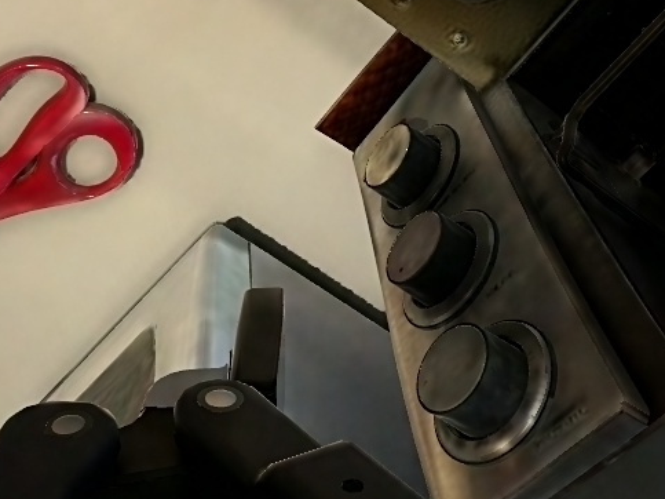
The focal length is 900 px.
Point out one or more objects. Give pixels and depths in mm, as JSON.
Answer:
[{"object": "oven rack", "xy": [569, 138], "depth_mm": 289}]

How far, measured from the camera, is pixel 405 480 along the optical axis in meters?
0.411

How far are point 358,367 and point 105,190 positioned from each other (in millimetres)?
155

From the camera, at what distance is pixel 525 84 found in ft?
1.234

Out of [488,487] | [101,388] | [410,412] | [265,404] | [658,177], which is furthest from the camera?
[101,388]

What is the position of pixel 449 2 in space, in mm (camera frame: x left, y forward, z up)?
(-45, 353, 96)

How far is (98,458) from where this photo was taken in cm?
10.6

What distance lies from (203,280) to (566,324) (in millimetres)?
200

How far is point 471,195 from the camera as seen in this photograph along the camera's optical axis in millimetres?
331

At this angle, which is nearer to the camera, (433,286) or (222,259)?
(433,286)

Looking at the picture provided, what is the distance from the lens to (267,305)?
0.149 m

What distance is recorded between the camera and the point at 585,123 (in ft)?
1.278

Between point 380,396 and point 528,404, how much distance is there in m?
0.204

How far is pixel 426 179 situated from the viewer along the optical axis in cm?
35.2

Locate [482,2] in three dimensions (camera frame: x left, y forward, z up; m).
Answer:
(-0.058, 0.354, 0.096)

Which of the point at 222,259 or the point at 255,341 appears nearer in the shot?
the point at 255,341

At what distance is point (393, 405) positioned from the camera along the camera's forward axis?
1.481 feet

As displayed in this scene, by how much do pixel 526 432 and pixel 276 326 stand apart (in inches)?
5.08
